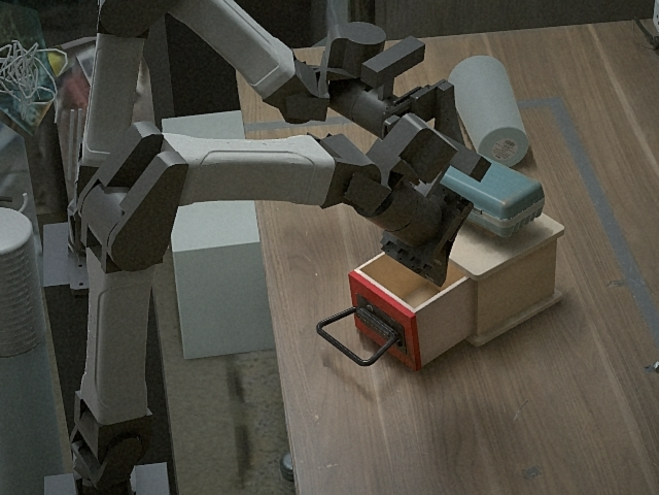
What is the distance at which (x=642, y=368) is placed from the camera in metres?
2.152

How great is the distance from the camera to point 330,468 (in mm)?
2032

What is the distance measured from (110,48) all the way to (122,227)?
1.647ft

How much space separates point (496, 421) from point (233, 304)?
145.3cm

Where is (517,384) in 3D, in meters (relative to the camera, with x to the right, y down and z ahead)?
(0.226, 0.164, 2.138)

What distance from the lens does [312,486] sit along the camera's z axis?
201.1 centimetres

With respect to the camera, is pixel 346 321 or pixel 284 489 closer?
pixel 346 321

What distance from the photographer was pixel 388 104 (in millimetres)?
2230

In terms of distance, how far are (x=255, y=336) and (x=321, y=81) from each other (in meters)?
1.336

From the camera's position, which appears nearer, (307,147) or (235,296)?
(307,147)

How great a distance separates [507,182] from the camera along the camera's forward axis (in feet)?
7.082

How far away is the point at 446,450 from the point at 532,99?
771mm

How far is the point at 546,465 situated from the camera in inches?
79.67

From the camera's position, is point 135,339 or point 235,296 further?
point 235,296

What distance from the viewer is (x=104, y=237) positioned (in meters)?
1.754

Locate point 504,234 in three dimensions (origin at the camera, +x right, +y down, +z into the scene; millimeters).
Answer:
(210, -15, 2142)

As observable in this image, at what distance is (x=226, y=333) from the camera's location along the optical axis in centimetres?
352.5
